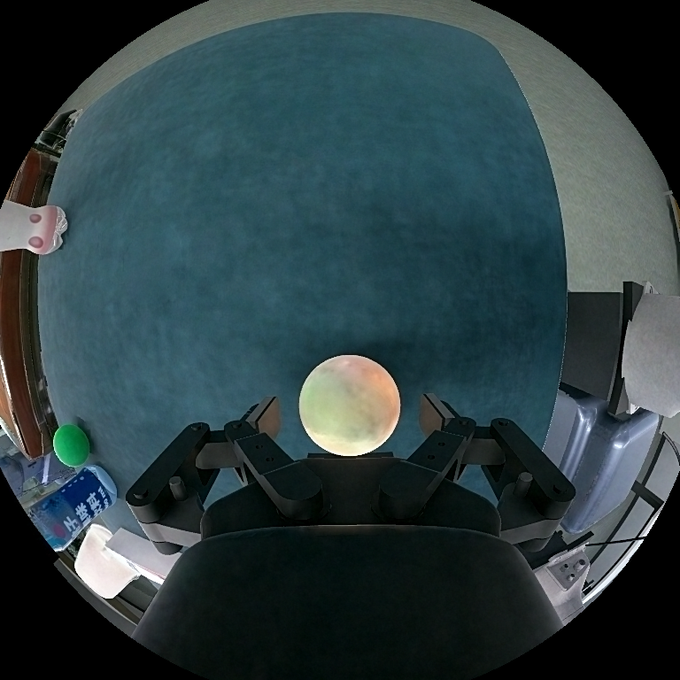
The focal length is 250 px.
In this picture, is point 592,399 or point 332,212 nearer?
point 332,212

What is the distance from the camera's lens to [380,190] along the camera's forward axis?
16.4cm

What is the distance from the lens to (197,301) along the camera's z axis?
179 millimetres

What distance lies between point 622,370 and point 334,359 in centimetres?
35.5

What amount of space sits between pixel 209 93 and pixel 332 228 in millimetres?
227

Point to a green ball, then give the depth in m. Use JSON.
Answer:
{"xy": [77, 442], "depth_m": 0.181}

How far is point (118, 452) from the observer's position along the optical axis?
0.687 feet

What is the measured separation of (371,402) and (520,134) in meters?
0.295

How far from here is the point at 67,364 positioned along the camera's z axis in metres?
0.196

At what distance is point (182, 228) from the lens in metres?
0.171

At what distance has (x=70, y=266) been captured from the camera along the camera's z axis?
0.580ft

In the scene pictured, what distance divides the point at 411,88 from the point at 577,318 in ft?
1.196

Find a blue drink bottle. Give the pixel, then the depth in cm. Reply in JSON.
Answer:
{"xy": [104, 494], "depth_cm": 18.9}

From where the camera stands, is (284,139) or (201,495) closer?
(201,495)

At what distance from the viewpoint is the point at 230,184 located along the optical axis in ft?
0.541

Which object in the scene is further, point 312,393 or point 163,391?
point 163,391

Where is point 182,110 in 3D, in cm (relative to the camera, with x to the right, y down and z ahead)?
(-17.0, -24.9, 15.0)

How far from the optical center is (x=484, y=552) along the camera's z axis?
0.066 feet

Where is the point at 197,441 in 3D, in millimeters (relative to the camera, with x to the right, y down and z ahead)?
(-58, 41, 84)
